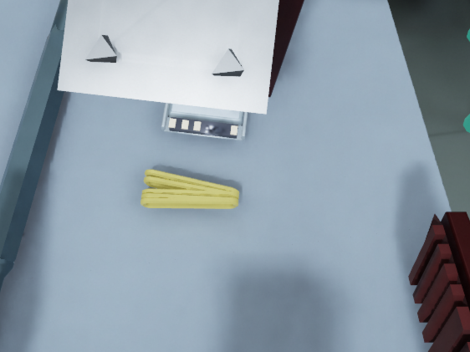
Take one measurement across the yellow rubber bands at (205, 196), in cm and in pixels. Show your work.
True size ≈ 2.4 cm
Edges: (147, 188), (238, 201)
Size in pixels = √((238 - 147)² + (201 - 188)²) = 92 px
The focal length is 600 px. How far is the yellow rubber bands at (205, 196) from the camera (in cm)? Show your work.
Distance from the camera = focal length · true size / size in pixels = 600 · 2.4 / 92 = 15.7 cm
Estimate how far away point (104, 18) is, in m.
0.08
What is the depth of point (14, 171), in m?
0.16
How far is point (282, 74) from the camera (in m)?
0.18
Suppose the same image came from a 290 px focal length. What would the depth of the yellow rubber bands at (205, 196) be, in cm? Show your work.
Distance from the camera = focal length · true size / size in pixels = 290 · 2.4 / 92 = 7.6 cm
